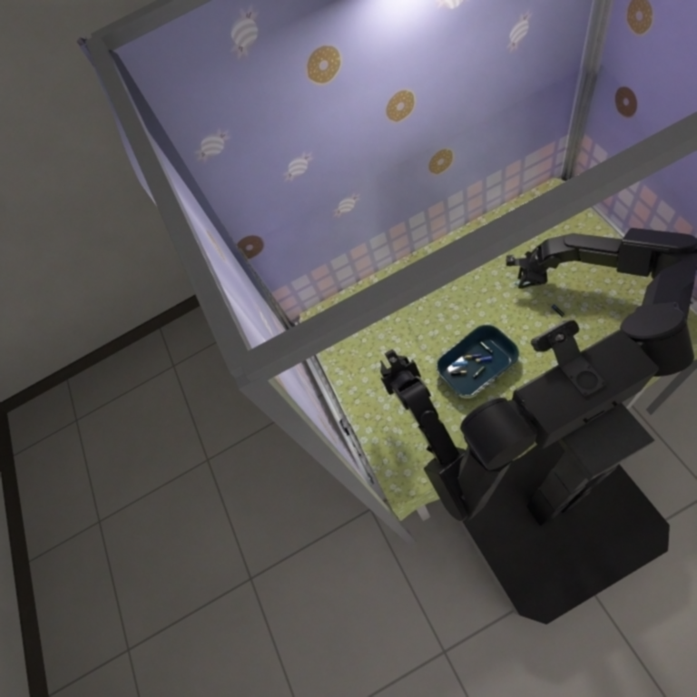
Q1. Check whether pixel [323, 326] lies at a greater depth than the dark blue storage box located at [497, 342]. (Y/N)
A1. N.

Q2. Please tell me the depth of pixel [514, 637] as seen from the camera. No need to be exact. Don't use digits.
A2. One hundred eighty-nine centimetres.

Q3. If I'm looking through this camera, how far away is pixel [163, 360]? No need to be exact. Don't use digits.
A3. Two hundred eighty centimetres.

Q4. is pixel [407, 389] nearer to camera compared to pixel [539, 528]
(Y/N)
A4. Y.

Q5. In terms of distance from the camera, does pixel [654, 642] exceed pixel [484, 503]? (Y/N)
A5. Y.

Q6. Straight-line distance, the dark blue storage box located at [497, 342] to pixel [407, 389]? No need to be exact. Don't use digits.
A6. Forty-eight centimetres.

